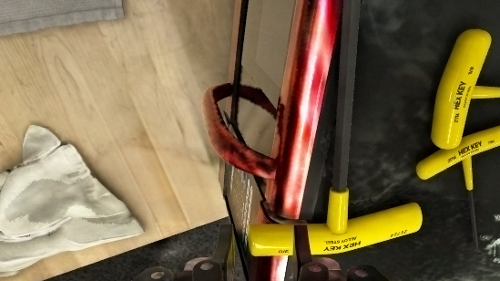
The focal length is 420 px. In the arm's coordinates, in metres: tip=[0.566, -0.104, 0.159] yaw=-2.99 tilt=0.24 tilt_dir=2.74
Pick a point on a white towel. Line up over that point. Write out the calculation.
White towel: at (25, 202)
Going straight down, the gripper lands at: (236, 150)
Gap right in the image ≈ -0.240 m
Gap up in the image ≈ -0.140 m
Image right, in the arm's axes = (cos(yaw), sin(yaw)) = (cos(-2.99), sin(-2.99)) = (-0.989, -0.151)
Image up, in the arm's axes = (-sin(yaw), cos(yaw)) = (0.151, -0.989)
Move = gap right * image right + gap up * image up = -0.240 * (-0.989, -0.151) + (-0.140) * (0.151, -0.989) = (0.216, 0.175) m
Goal = tip + move = (0.566, -0.104) + (0.216, 0.175) = (0.782, 0.071) m
Distance to move = sqrt(0.216^2 + 0.175^2) = 0.278 m
Already lined up (within 0.02 m)? 0.278 >= 0.02, so no
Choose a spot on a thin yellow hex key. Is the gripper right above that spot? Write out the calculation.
Thin yellow hex key: at (457, 154)
Going straight down, the gripper lands at: (236, 150)
Gap right in the image ≈ 0.154 m
Gap up in the image ≈ 0.005 m
Image right, in the arm's axes = (cos(yaw), sin(yaw)) = (cos(-2.99), sin(-2.99)) = (-0.989, -0.151)
Image up, in the arm's axes = (-sin(yaw), cos(yaw)) = (0.151, -0.989)
Move = gap right * image right + gap up * image up = 0.154 * (-0.989, -0.151) + 0.005 * (0.151, -0.989) = (-0.152, -0.028) m
Goal = tip + move = (0.566, -0.104) + (-0.152, -0.028) = (0.414, -0.132) m
Distance to move = sqrt((-0.152)^2 + (-0.028)^2) = 0.155 m
Lined up (within 0.02 m)? 0.155 >= 0.02, so no
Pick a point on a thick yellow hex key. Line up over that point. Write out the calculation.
Thick yellow hex key: at (455, 103)
Going straight down, the gripper lands at: (236, 150)
Gap right in the image ≈ 0.140 m
Gap up in the image ≈ 0.046 m
Image right, in the arm's axes = (cos(yaw), sin(yaw)) = (cos(-2.99), sin(-2.99)) = (-0.989, -0.151)
Image up, in the arm's axes = (-sin(yaw), cos(yaw)) = (0.151, -0.989)
Move = gap right * image right + gap up * image up = 0.140 * (-0.989, -0.151) + 0.046 * (0.151, -0.989) = (-0.132, -0.067) m
Goal = tip + move = (0.566, -0.104) + (-0.132, -0.067) = (0.434, -0.171) m
Distance to move = sqrt((-0.132)^2 + (-0.067)^2) = 0.148 m
Already lined up (within 0.02 m)? 0.148 >= 0.02, so no
